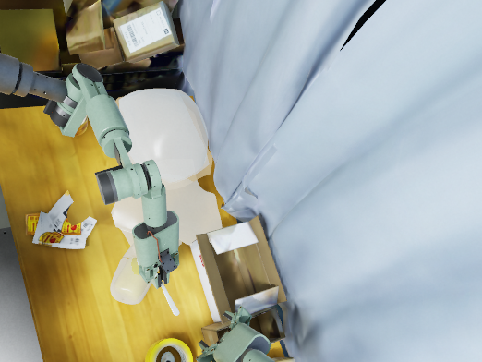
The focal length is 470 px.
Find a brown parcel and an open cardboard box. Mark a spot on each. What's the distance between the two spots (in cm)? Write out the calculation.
Brown parcel: at (136, 44), depth ≈ 125.9 cm
Open cardboard box: at (246, 274), depth ≈ 130.1 cm
Offset in the image plane ≈ 69.4 cm
Depth offset = 130.1 - 125.9 = 4.2 cm
Distance = √(offset in the image plane² + depth offset²) = √(69.4² + 4.2²) = 69.5 cm
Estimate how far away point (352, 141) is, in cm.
79.1
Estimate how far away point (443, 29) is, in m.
0.547
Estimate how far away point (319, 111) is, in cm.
77.7
